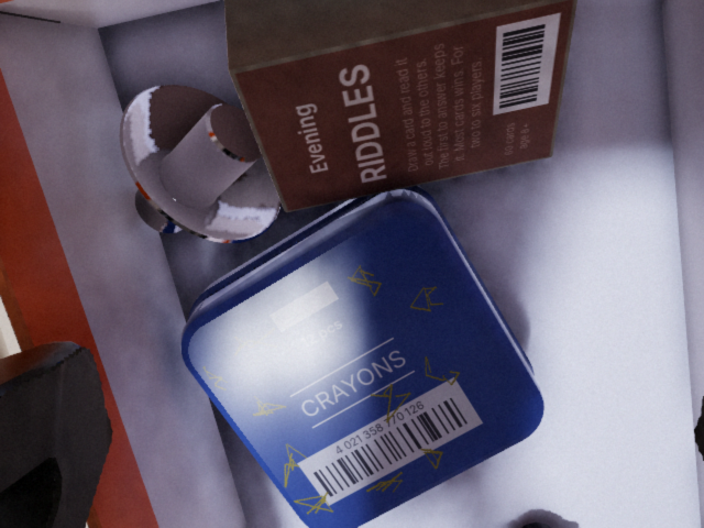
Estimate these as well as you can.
the blue tin case located at 338,211 camera range:
14.4 centimeters
distance camera to the spot at pixel 405,352:
13.7 centimeters
the spot at pixel 608,524 camera range:
18.1 centimeters
the spot at pixel 365,176 depth estimate:
13.1 centimeters
